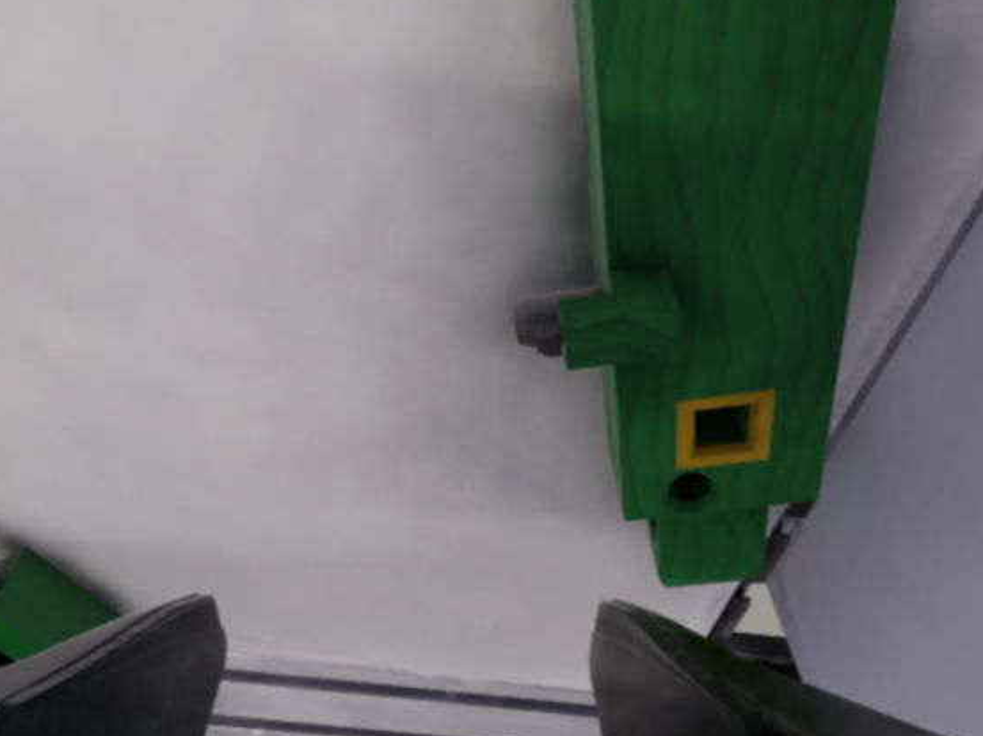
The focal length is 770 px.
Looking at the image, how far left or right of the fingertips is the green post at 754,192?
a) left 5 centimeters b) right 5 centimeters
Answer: b) right 5 centimeters
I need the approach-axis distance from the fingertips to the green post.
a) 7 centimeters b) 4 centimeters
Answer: b) 4 centimeters
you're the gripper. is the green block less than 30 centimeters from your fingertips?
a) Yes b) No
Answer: a) Yes
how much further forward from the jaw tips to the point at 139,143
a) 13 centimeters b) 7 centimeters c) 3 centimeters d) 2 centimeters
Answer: b) 7 centimeters
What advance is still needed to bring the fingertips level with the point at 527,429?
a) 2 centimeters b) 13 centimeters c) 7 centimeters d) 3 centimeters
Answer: c) 7 centimeters
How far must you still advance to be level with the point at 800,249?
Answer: 4 centimeters.
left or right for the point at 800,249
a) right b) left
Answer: a) right
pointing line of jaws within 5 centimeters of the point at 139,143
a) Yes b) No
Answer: b) No
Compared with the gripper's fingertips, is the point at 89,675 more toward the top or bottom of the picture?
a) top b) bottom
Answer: b) bottom
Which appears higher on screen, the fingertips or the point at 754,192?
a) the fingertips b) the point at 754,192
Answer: b) the point at 754,192
